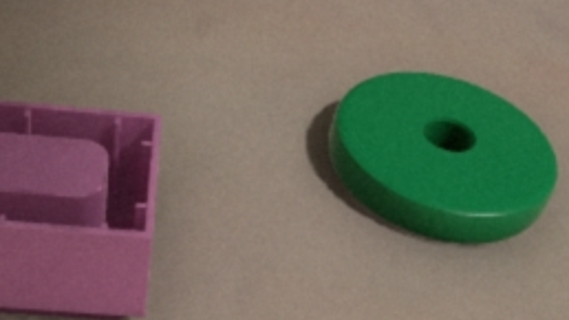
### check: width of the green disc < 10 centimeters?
yes

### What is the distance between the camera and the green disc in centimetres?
20.9 centimeters

